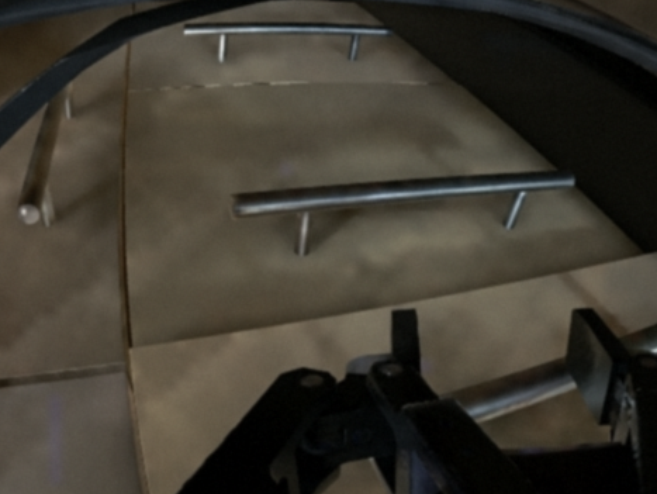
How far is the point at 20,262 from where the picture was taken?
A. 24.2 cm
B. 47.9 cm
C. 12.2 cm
A. 24.2 cm
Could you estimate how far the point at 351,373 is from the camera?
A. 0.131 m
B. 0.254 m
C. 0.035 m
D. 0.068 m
A. 0.131 m
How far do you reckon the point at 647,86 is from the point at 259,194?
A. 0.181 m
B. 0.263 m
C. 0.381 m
B. 0.263 m
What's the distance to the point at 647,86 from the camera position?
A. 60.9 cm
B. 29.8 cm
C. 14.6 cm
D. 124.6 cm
B. 29.8 cm
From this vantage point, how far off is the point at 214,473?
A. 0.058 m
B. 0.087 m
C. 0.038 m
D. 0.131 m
B. 0.087 m
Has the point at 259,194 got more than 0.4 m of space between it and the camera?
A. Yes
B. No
B. No
